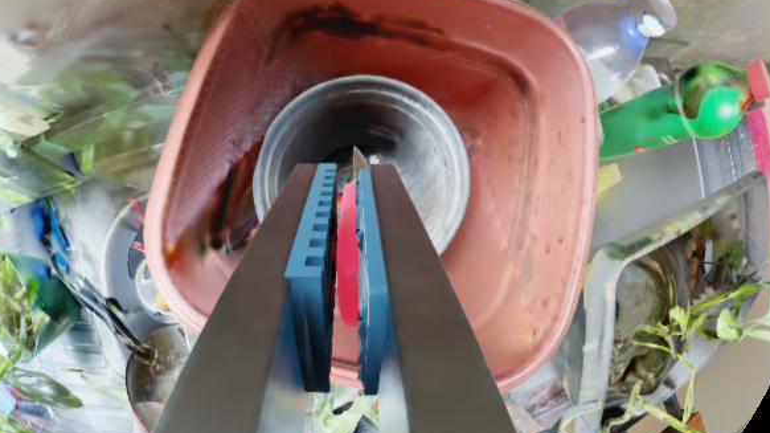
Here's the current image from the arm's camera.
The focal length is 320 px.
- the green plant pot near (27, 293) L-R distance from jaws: left 0.361 m
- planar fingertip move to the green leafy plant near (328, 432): left 0.025 m, down 0.279 m
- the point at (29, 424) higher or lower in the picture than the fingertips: lower
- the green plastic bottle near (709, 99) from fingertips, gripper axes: right 0.313 m, up 0.045 m, forward 0.088 m
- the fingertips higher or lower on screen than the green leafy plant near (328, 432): higher
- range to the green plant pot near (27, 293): 0.192 m
